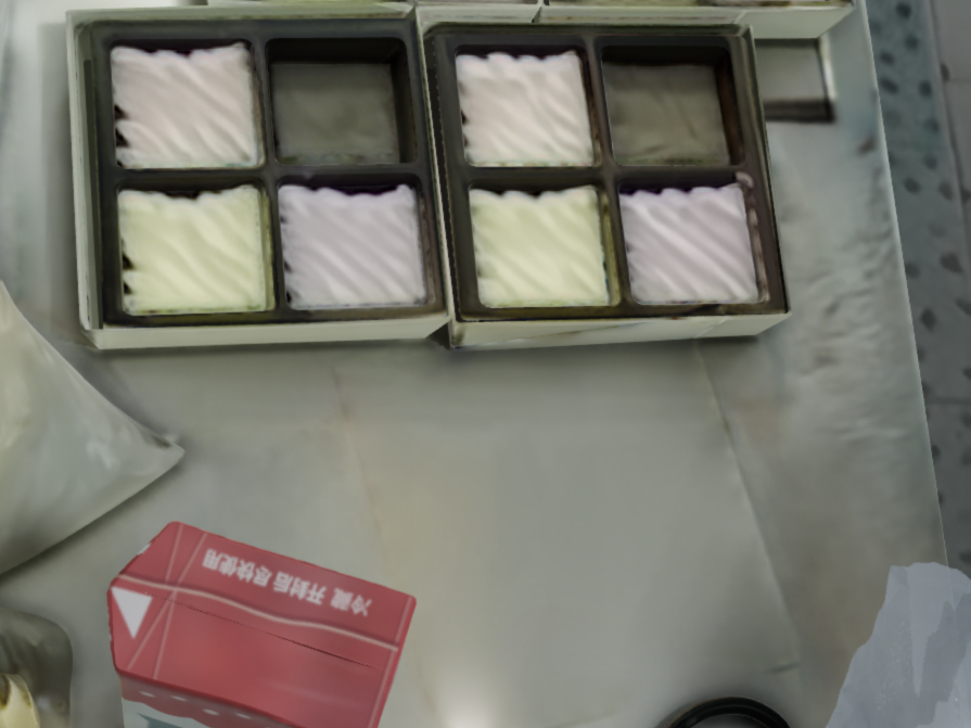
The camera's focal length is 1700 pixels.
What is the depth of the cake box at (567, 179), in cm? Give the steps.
Real size ≈ 17.6 cm
Endpoints: (438, 187), (771, 167)
Size in pixels = √((771 − 438)² + (187 − 167)²) = 334 px
Distance = focal length × real size ÷ size in pixels = 1700 × 17.6 ÷ 334 = 89.6 cm
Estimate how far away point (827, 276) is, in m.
0.91
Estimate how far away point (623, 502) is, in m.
0.85
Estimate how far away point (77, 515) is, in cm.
79.5
